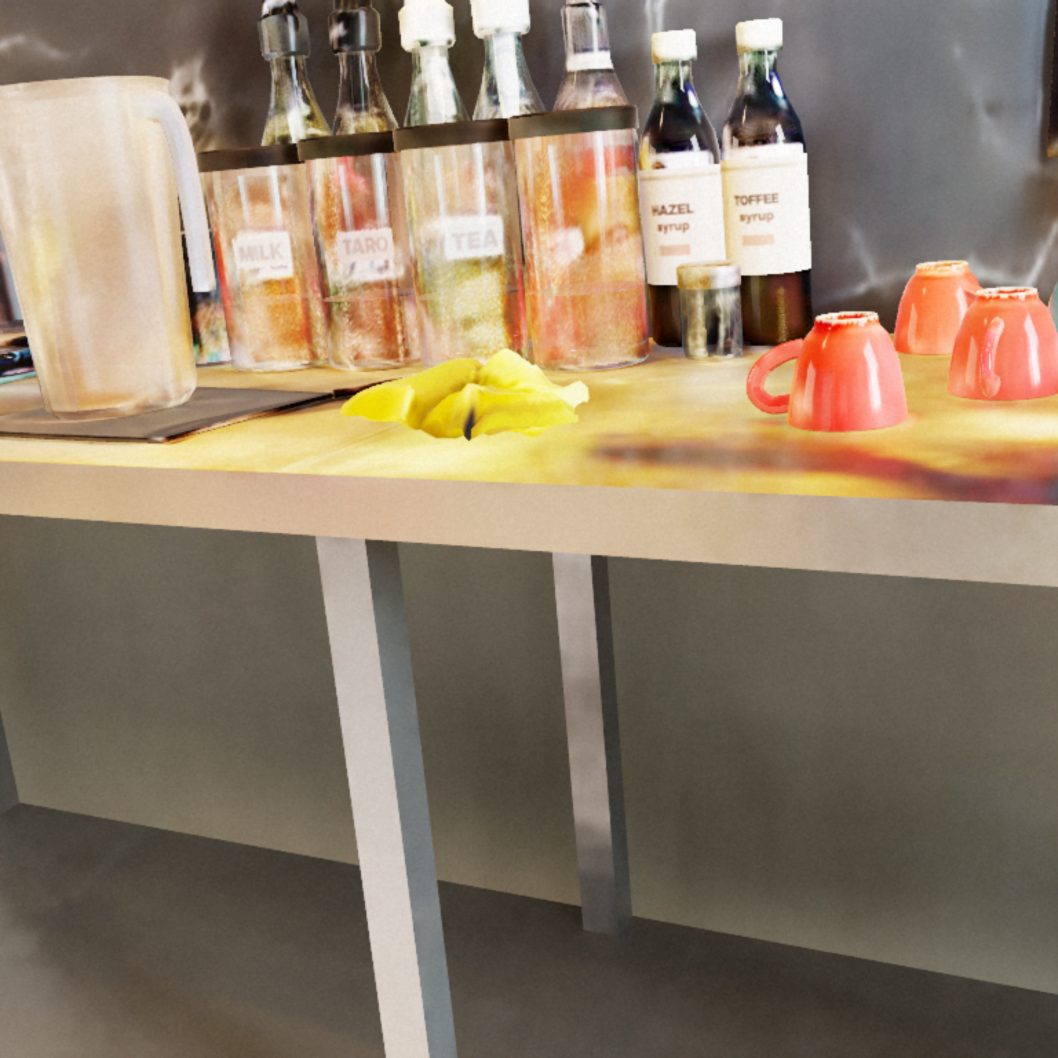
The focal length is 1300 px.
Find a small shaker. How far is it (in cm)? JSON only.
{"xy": [703, 309], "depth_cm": 93.5}
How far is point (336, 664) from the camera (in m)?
0.807
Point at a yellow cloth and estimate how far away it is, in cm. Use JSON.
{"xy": [475, 407], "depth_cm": 71.0}
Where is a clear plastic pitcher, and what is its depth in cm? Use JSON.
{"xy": [91, 347], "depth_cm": 88.7}
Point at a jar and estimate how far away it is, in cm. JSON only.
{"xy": [452, 218], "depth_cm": 95.9}
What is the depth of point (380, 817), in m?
0.828
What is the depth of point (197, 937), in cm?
124.5
